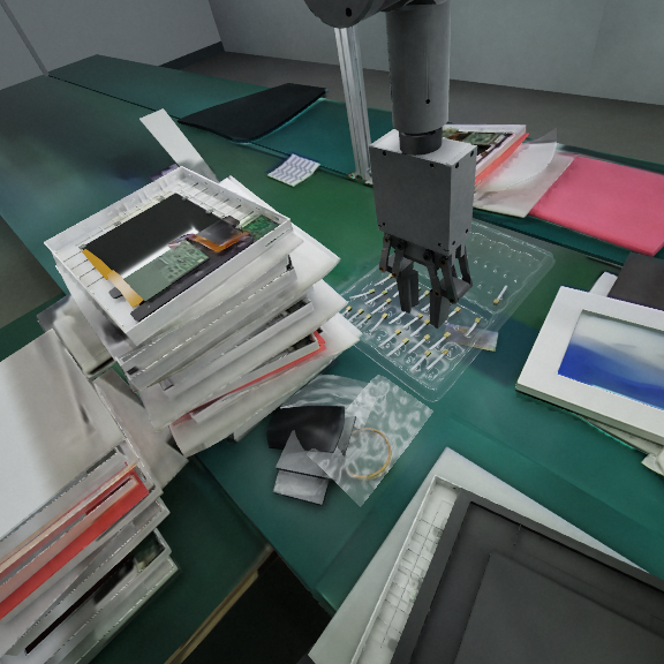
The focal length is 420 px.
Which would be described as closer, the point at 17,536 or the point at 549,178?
the point at 17,536

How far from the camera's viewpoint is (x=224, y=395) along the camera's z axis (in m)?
0.660

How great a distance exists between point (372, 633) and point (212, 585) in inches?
10.68

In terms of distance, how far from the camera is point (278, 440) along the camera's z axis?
719 mm

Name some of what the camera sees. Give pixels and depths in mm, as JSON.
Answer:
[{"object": "clear plastic bag", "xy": [376, 400], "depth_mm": 738}]

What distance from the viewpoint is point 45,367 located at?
2.362 feet

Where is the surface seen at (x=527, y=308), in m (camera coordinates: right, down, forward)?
(0.393, -0.048, 0.828)

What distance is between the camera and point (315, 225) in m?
1.165

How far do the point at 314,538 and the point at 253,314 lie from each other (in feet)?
1.111

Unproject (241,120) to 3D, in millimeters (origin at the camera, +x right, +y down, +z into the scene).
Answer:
(-379, -888, 1747)

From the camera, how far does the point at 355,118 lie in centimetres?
113.0

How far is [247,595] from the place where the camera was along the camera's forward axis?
1218mm

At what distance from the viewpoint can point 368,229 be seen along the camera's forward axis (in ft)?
3.627

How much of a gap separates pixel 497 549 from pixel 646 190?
3.018 feet

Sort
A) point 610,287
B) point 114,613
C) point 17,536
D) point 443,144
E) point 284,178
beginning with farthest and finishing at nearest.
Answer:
point 284,178, point 610,287, point 114,613, point 17,536, point 443,144

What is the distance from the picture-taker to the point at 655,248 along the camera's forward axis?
847 mm

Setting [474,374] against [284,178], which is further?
[284,178]

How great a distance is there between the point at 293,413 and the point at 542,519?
16.29 inches
